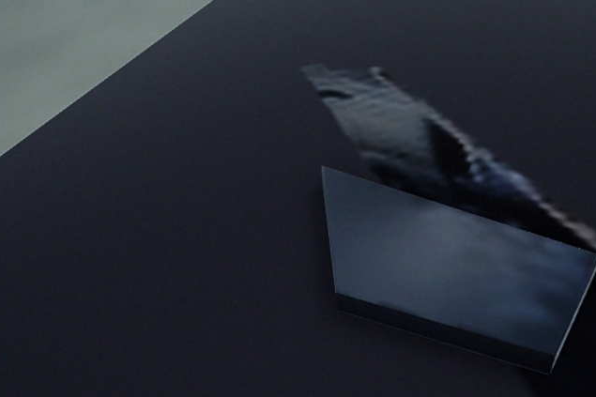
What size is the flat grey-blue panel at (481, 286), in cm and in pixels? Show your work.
Real size ≈ 5.6 cm
Opposite edges: (329, 237), (575, 316)
Apparent size = √((575 − 329)² + (316 − 237)²) = 258 px
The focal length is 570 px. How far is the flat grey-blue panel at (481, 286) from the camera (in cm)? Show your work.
Depth = focal length × real size ÷ apparent size = 570 × 5.6 ÷ 258 = 12.4 cm
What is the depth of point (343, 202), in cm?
14.7
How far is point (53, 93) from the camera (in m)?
1.356
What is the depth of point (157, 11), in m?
1.624
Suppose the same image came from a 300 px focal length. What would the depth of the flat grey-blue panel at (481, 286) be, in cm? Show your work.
Depth = focal length × real size ÷ apparent size = 300 × 5.6 ÷ 258 = 6.5 cm
